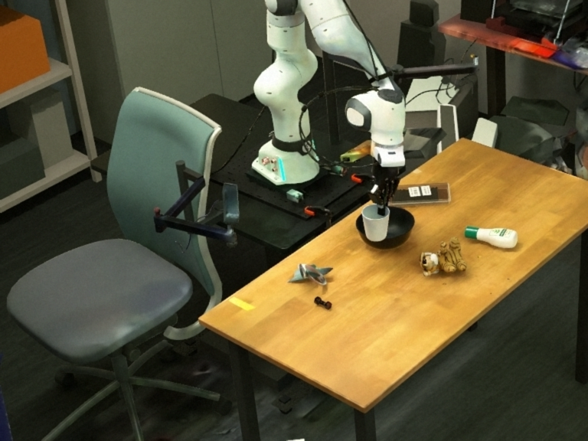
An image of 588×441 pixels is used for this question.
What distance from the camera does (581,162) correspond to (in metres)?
4.896

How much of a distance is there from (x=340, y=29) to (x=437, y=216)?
69.5cm

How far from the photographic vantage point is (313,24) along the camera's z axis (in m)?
3.366

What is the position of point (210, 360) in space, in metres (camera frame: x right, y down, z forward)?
(-0.298, 0.499, 4.409)

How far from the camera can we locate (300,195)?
3.782 m

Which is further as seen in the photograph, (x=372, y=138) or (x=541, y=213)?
(x=541, y=213)

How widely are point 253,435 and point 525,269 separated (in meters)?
0.920

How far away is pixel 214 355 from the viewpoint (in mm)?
4324

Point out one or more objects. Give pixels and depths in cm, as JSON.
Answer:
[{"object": "white dressing bottle", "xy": [504, 237], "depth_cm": 351.9}, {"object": "cup", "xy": [371, 224], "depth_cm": 341.0}, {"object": "tiger plushie", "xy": [442, 259], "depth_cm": 345.0}]

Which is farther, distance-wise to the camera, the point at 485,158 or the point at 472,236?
the point at 485,158

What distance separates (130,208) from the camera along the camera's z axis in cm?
405.5

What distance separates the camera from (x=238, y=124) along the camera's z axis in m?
4.310

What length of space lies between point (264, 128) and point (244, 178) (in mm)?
347

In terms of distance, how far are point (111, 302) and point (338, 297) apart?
79.3 centimetres

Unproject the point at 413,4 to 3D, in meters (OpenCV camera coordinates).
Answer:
(0.493, -0.896, 5.140)

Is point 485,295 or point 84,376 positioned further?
point 84,376

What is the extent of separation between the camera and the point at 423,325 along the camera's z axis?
3283 millimetres

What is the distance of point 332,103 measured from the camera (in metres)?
4.043
